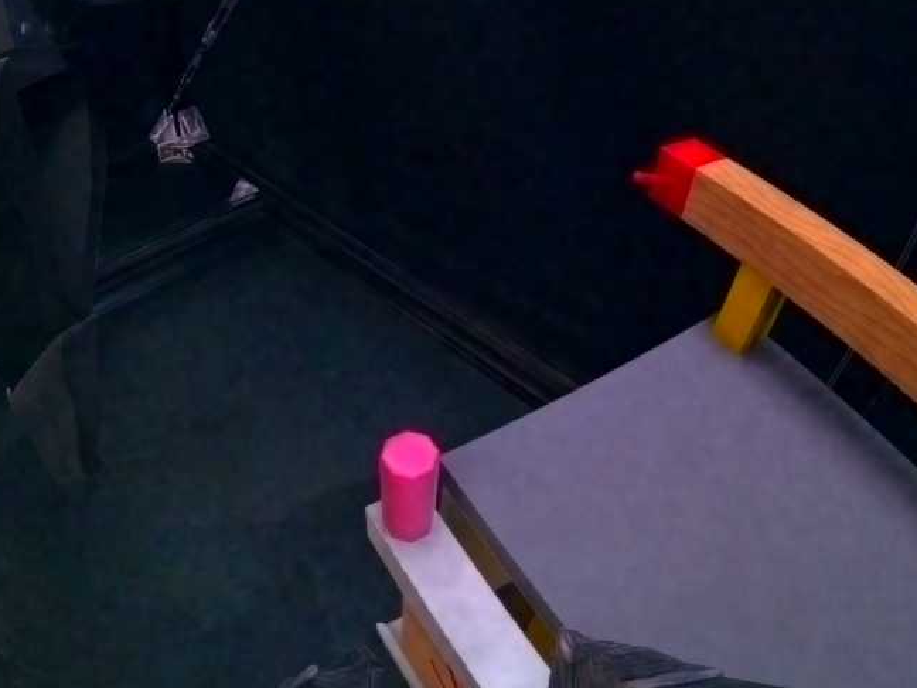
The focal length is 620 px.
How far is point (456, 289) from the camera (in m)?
0.415
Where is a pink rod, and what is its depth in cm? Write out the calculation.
Location: (404, 500)
Edge pixels: (380, 483), (437, 489)
Size in pixels = √((437 - 380)² + (489 - 483)²) = 57 px
True size ≈ 1.2 cm
Distance = focal length × true size / size in pixels = 620 × 1.2 / 57 = 13.1 cm
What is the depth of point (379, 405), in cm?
35.9
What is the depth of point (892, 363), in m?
0.126
